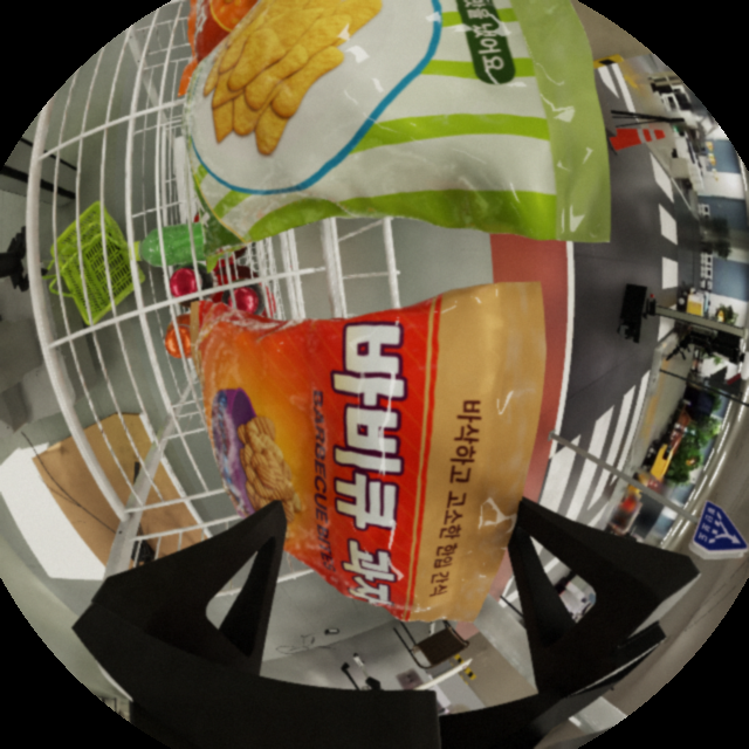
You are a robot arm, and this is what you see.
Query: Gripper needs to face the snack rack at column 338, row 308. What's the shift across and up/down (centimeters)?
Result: 3.7 cm to the left and 6.4 cm up should do it.
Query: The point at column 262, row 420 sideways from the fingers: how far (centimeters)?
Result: From here, 5.6 cm to the left.
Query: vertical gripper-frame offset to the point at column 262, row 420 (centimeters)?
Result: Around 2.8 cm up, I think.
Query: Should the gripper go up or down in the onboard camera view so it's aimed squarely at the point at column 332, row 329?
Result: Go up.
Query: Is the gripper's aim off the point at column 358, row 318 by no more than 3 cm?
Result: nope
